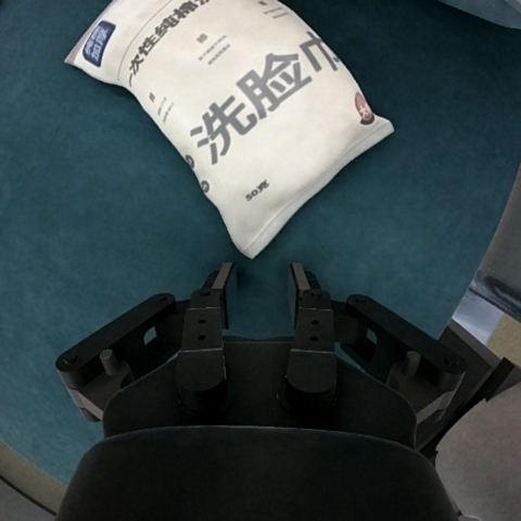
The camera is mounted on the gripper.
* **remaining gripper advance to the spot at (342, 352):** 0.006m
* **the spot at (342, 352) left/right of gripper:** right
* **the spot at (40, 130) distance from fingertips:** 0.195m
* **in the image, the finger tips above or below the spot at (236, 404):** above
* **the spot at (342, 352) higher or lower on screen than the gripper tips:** lower
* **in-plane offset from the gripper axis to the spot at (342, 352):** right: 0.054m, down: 0.059m
